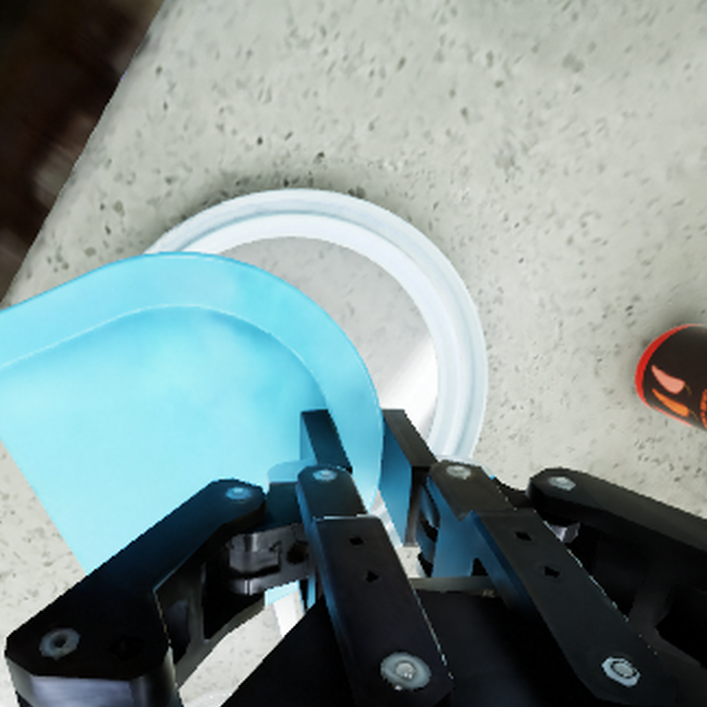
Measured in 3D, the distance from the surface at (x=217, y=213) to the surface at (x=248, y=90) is 4.8 centimetres.
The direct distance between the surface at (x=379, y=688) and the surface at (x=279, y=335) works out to 9.5 centimetres.
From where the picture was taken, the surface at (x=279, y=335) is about 14.7 centimetres away.
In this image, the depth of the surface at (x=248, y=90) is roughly 25.6 centimetres.
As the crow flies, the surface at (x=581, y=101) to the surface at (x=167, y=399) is 23.1 centimetres.
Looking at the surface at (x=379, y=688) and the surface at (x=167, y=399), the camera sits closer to the surface at (x=379, y=688).
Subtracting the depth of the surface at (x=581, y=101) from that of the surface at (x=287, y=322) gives -15.4 centimetres.
